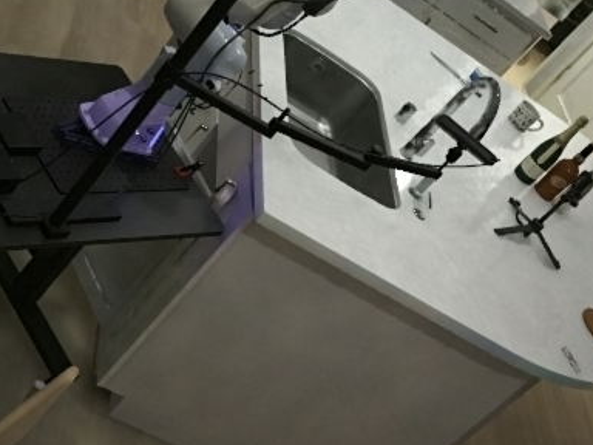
Query: Of the surface at <410, 377> and the patterned white mug at <524, 116>, which has the smaller depth?
Result: the surface at <410, 377>
Query: Of the dining chair at <36, 399> and the surface at <54, 2>, which has the smaller depth?
Result: the dining chair at <36, 399>
Query: Of the green champagne bottle at <524, 169> and the chrome faucet at <451, 105>, which has the smaller depth?
Result: the chrome faucet
Query: Of the amber liquor bottle at <561, 183> and the surface at <389, 394>, which has the smaller depth?
Result: the surface at <389, 394>
Query: Of the surface at <22, 65> and the surface at <132, 421>, which has the smaller depth?
Result: the surface at <22, 65>
Query: What is the Euclidean distance between the green champagne bottle at <524, 169> and the amber liquor bottle at <561, 183>?
Result: 0.14 m
Query: Distance from the dining chair at <36, 399> to the patterned white mug at <524, 116>?
Result: 2.81 m
Query: Depth of the surface at <226, 328> from the viewer?
Result: 3.09 m
